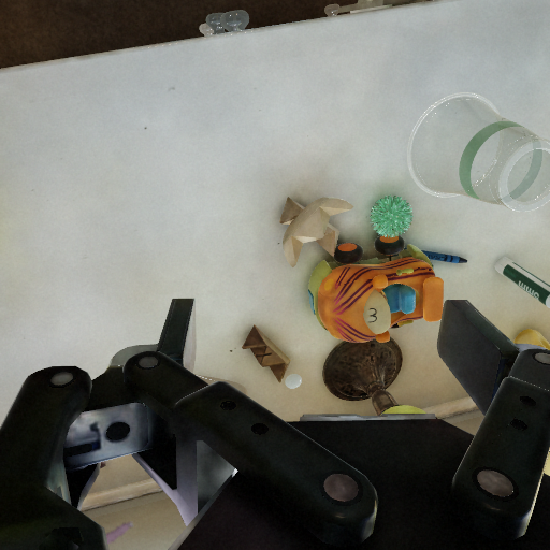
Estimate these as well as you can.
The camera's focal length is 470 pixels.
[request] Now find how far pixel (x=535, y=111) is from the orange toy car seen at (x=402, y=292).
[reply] About 212 mm
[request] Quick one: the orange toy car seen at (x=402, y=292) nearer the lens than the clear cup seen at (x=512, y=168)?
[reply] Nope
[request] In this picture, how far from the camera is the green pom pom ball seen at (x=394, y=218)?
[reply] About 427 mm
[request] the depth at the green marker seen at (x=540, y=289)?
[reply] About 448 mm
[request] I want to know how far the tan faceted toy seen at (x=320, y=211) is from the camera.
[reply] About 398 mm
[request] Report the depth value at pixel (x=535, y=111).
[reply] About 443 mm
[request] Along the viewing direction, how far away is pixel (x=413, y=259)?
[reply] About 451 mm
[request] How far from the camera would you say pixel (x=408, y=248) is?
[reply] About 465 mm
